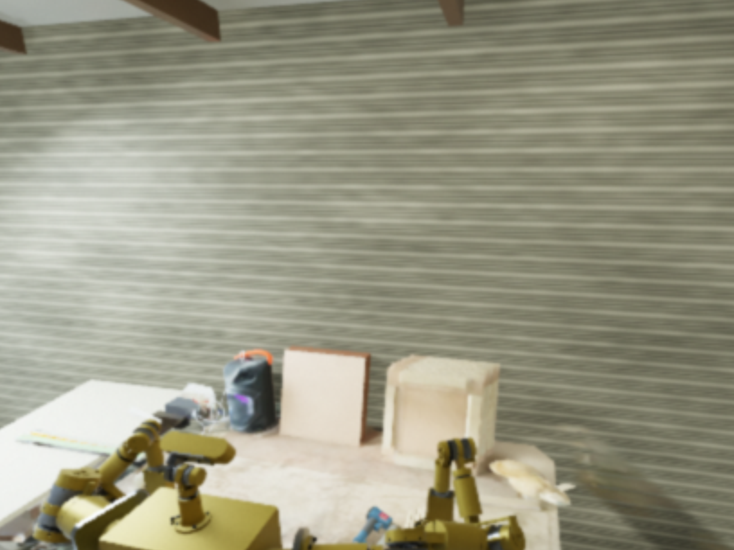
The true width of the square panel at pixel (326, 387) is 0.4 m.
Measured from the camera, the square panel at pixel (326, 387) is 2.3 m away.
